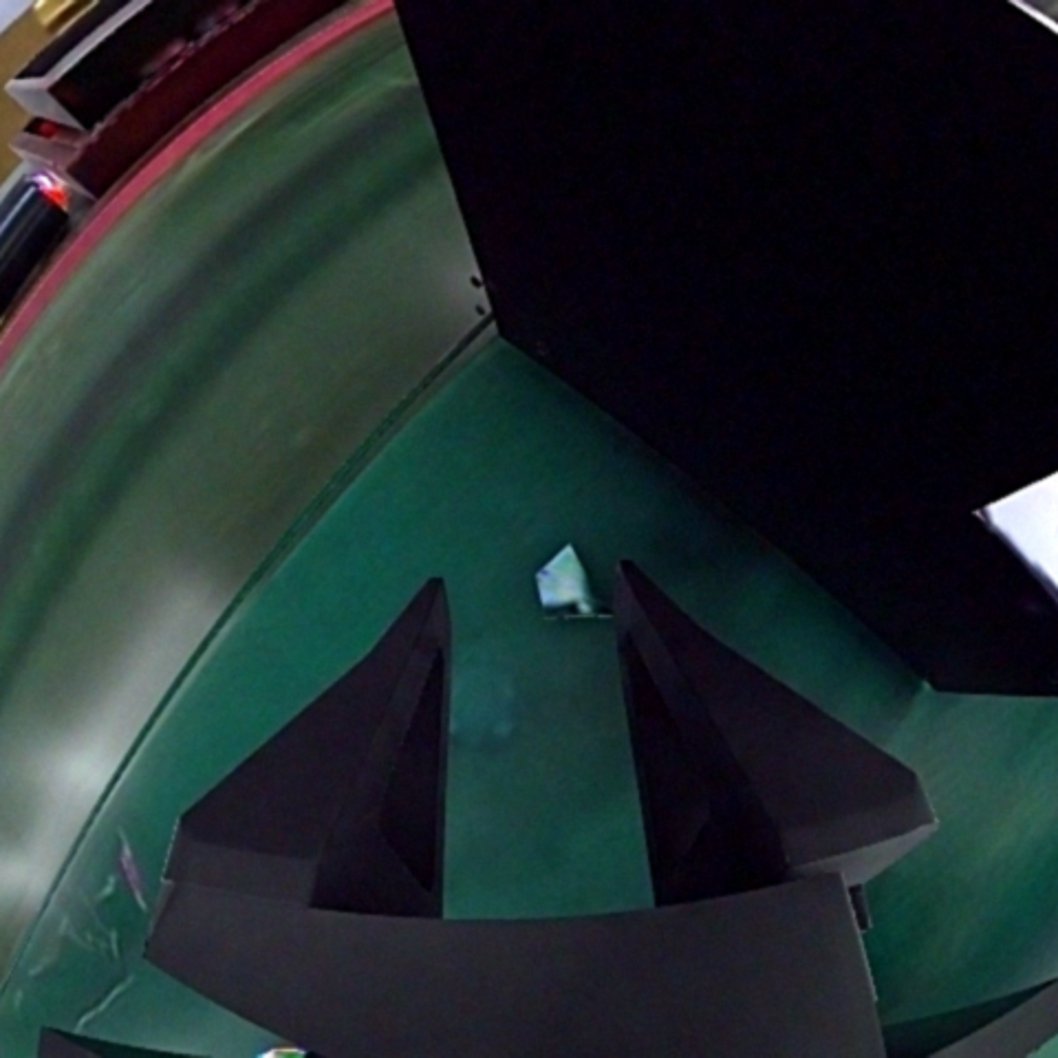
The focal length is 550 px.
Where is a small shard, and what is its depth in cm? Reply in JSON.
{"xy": [574, 589], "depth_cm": 15.9}
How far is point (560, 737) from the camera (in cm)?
15.4
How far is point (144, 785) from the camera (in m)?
0.160
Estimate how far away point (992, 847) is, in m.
0.128
